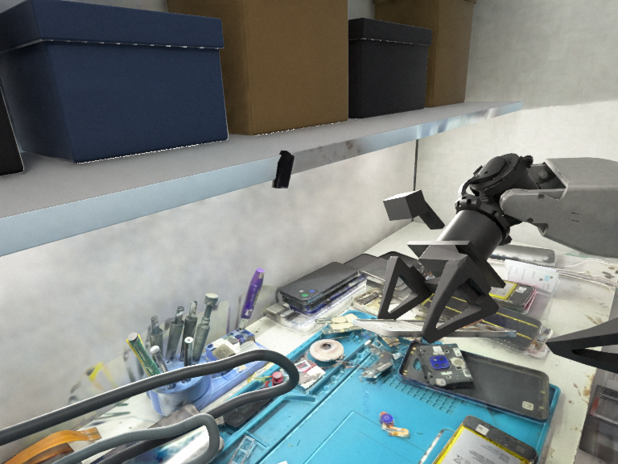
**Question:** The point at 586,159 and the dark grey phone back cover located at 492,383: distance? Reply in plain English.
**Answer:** Going straight from the point at 586,159 to the dark grey phone back cover located at 492,383 covers 29.7 cm.

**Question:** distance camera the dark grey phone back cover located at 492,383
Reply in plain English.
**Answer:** In camera coordinates, the dark grey phone back cover located at 492,383 has a depth of 48.8 cm.

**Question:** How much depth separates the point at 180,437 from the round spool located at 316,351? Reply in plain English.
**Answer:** The depth of the round spool located at 316,351 exceeds that of the point at 180,437 by 12.9 cm.

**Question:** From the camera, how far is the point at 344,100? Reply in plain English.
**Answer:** The scene depth at the point at 344,100 is 50.2 cm.

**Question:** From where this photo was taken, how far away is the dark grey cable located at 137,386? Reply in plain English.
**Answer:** The depth of the dark grey cable located at 137,386 is 21.7 cm.

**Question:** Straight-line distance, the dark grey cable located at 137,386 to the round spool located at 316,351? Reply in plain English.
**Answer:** Straight-line distance, the dark grey cable located at 137,386 to the round spool located at 316,351: 34.8 cm.

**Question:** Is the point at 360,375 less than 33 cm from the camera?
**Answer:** No

